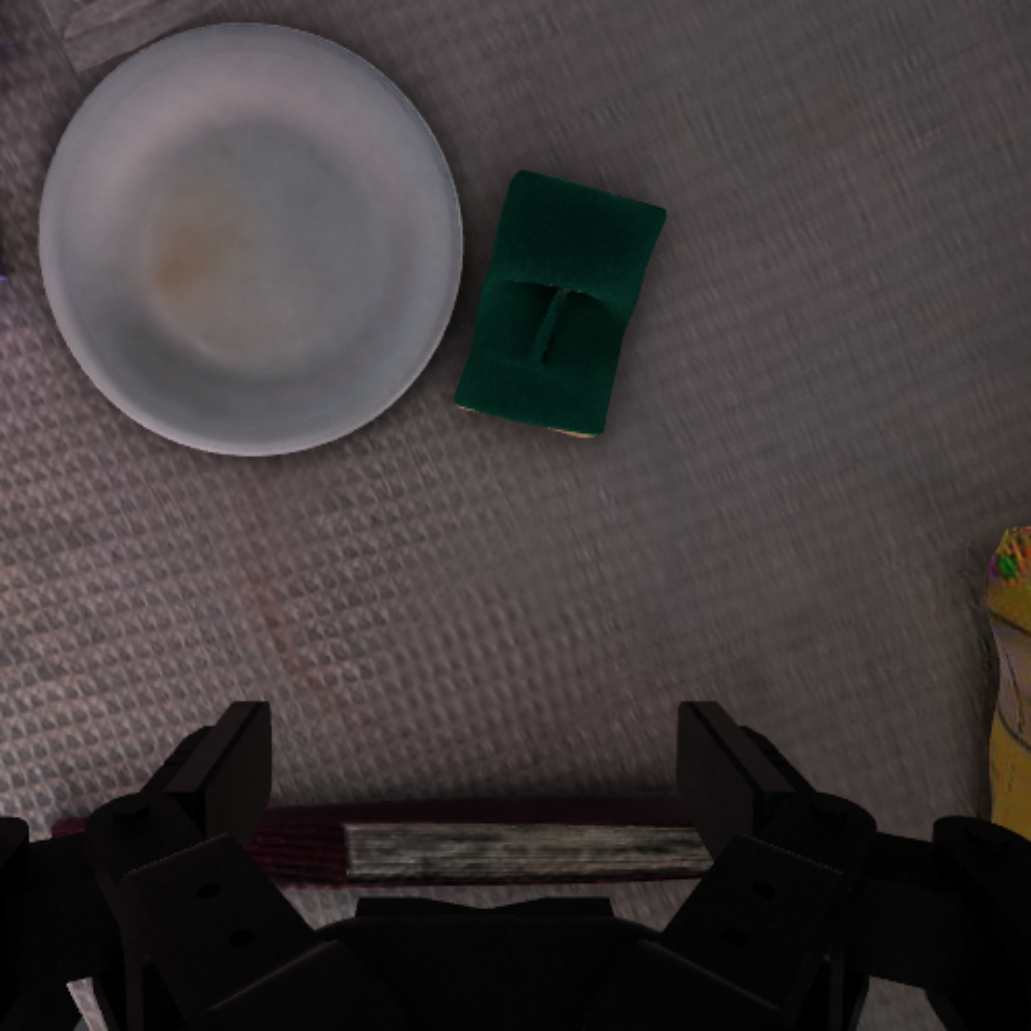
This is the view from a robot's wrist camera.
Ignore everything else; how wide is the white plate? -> The width of the white plate is 7.0 inches.
